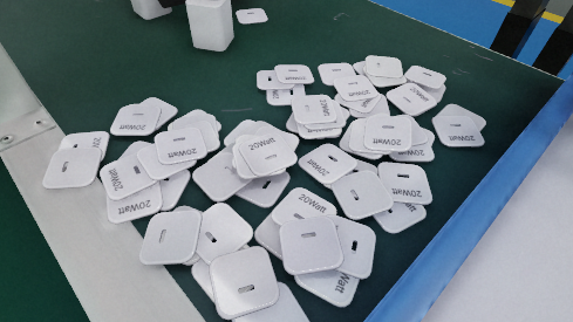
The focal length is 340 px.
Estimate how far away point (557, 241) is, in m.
0.184
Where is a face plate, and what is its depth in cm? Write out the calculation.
Position in the image: (184, 240)
Edge pixels: (144, 239), (199, 236)
Span in pixels = √((199 − 144)² + (239 − 236)²) = 55 px
Actual span ≈ 3.1 cm
Depth = focal length × actual span / span in pixels = 340 × 3.1 / 55 = 19.2 cm
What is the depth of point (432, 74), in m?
0.301
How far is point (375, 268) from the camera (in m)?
0.183
